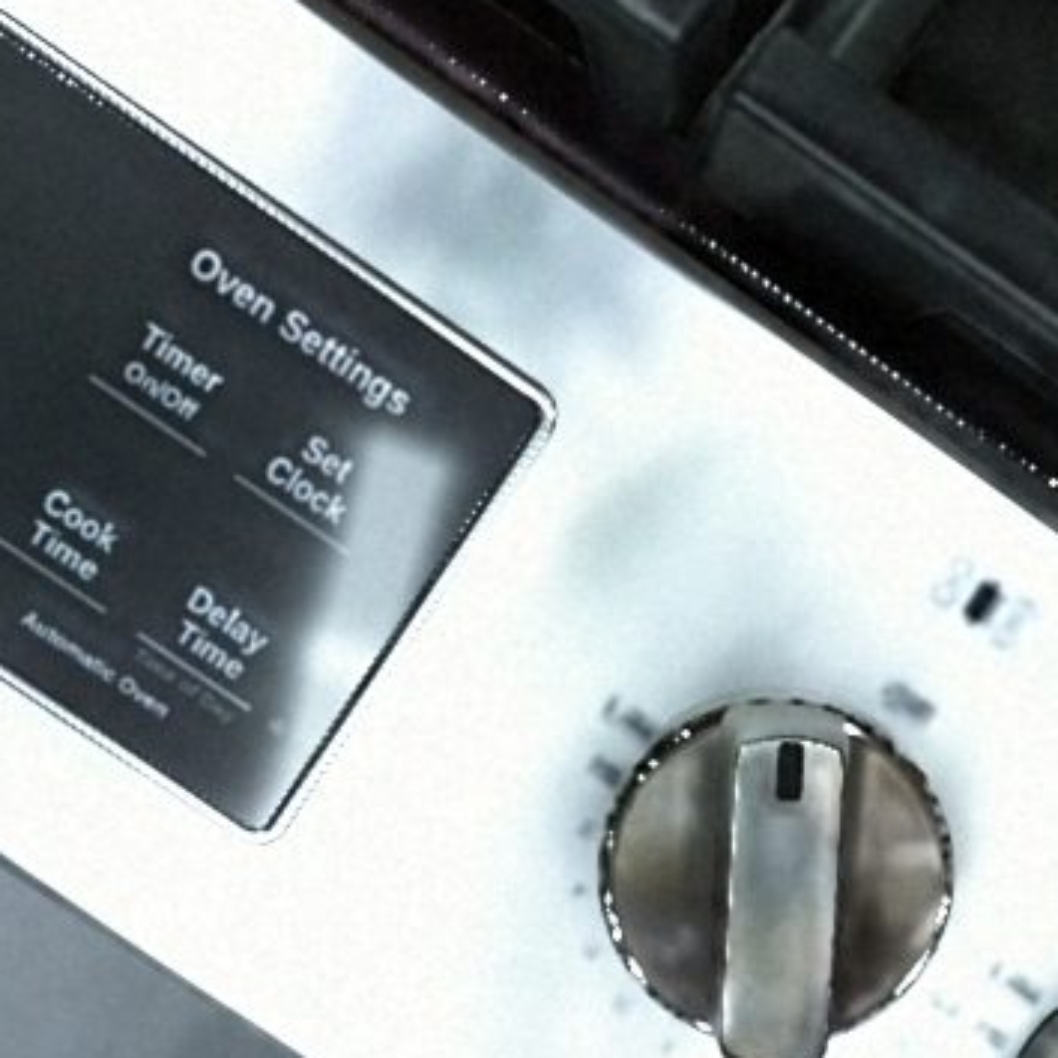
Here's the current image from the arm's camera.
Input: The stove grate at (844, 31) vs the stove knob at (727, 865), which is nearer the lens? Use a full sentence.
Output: For the stove grate at (844, 31) versus the stove knob at (727, 865), closer to the camera is the stove knob.
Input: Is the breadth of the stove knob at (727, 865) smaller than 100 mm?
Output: Yes.
